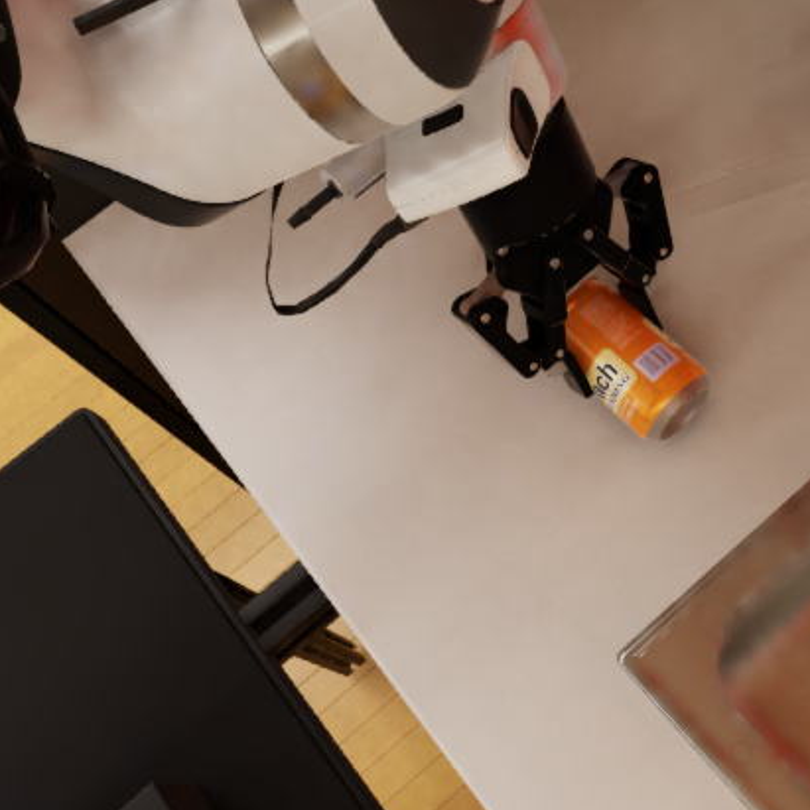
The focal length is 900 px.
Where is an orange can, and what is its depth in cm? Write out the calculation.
Location: (639, 351)
Endpoints: (595, 396), (655, 327)
Span in pixels = sqrt((655 - 595)**2 + (396 - 327)**2) = 91 px
True span ~ 5.5 cm
Depth = focal length * true span / span in pixels = 900 * 5.5 / 91 = 54.4 cm
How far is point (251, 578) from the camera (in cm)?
150.1
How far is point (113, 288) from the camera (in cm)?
67.6
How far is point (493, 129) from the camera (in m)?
0.383
